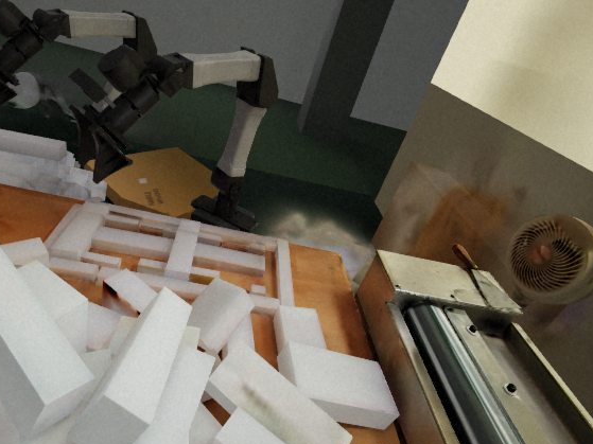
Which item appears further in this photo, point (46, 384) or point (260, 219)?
point (260, 219)

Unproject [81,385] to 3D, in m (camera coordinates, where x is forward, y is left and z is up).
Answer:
(0.326, 0.195, -0.146)

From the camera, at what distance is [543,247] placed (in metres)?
1.200

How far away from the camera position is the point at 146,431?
13.42 inches

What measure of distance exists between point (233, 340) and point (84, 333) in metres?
0.277

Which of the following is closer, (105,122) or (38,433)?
(38,433)

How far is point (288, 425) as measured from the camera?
0.506 meters

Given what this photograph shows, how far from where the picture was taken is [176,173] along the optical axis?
2336 mm

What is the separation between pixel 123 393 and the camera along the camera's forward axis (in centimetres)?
31.7

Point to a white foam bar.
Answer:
(158, 338)

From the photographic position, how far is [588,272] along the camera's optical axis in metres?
1.088

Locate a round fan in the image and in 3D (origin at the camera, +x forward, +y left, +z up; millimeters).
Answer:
(540,269), at (1194, -717, -138)

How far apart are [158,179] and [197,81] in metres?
1.607

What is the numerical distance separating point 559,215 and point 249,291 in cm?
97.1

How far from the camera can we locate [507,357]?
2.749ft

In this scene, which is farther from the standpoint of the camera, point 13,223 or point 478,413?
point 13,223

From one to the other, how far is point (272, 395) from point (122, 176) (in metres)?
1.943

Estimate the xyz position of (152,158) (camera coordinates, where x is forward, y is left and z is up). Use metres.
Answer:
(2.400, 0.976, 0.429)

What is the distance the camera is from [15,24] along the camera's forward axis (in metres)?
0.784
